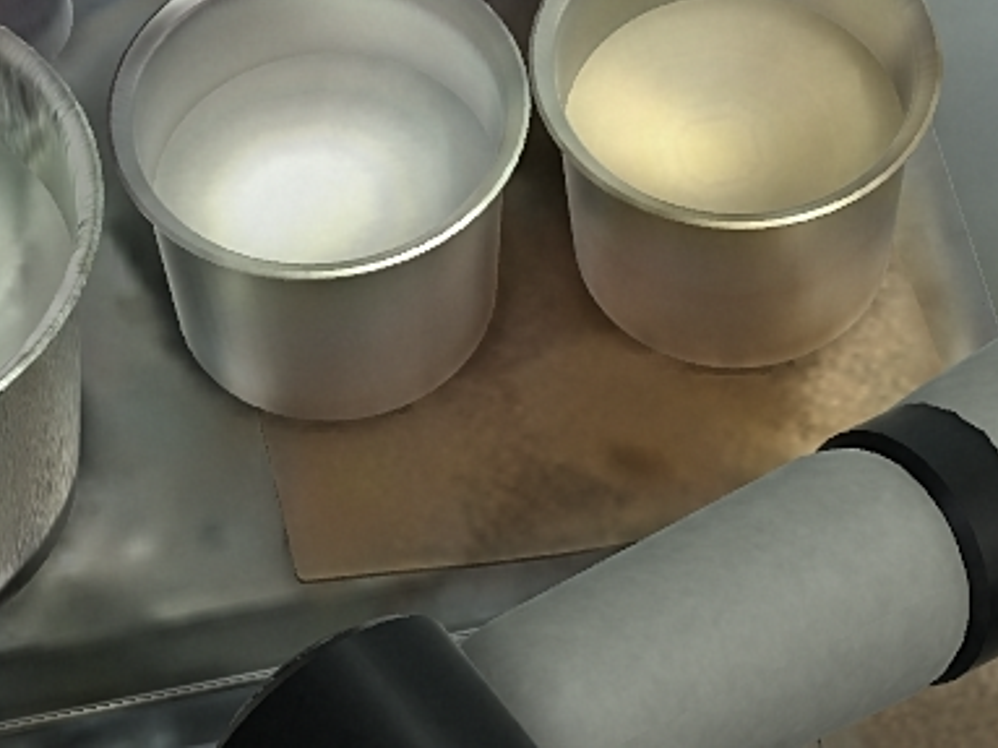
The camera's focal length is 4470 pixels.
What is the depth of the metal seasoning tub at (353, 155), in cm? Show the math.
True span ~ 11.8 cm
Opposite edges: (159, 249), (528, 97)
Apparent span = sqrt((528 - 159)**2 + (249 - 97)**2) = 399 px
Distance from the camera = focal length * true span / apparent span = 4470 * 11.8 / 399 = 132.2 cm
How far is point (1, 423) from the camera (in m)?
1.244
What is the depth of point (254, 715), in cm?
94.3
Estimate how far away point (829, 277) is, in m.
1.355
